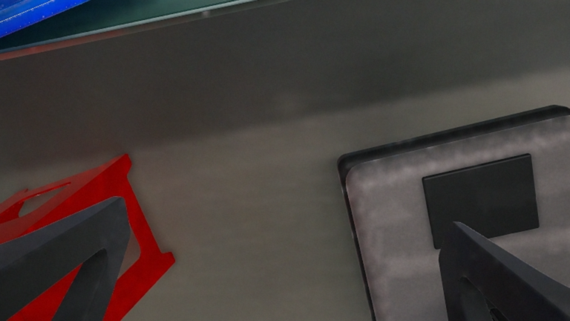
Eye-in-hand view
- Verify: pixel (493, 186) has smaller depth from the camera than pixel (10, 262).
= no
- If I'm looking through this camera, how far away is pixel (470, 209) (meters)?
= 0.795
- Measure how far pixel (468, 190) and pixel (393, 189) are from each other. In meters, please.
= 0.137
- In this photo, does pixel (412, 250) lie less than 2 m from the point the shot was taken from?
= yes
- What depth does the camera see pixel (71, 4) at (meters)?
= 0.184
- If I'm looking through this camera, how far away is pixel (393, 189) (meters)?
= 0.796
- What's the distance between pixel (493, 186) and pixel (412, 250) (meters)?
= 0.192
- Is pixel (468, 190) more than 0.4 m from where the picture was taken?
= yes
